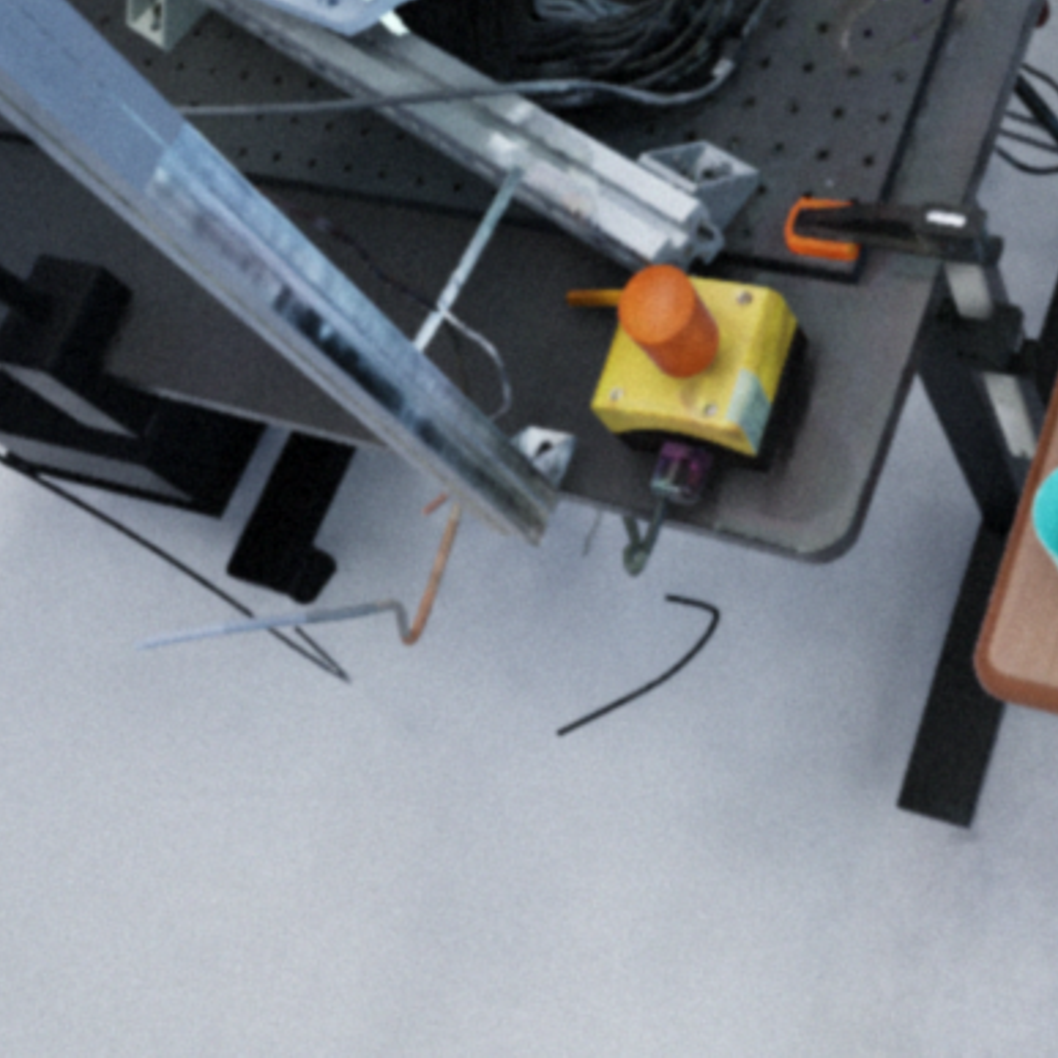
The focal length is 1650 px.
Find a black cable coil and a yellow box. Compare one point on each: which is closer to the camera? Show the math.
Black cable coil: at (564, 39), depth ≈ 86.7 cm
Yellow box: at (725, 354), depth ≈ 76.1 cm
Depths: 76.1 < 86.7
Closer to the camera: yellow box
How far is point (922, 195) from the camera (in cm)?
83.0
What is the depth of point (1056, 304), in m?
1.565
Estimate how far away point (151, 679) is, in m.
1.733
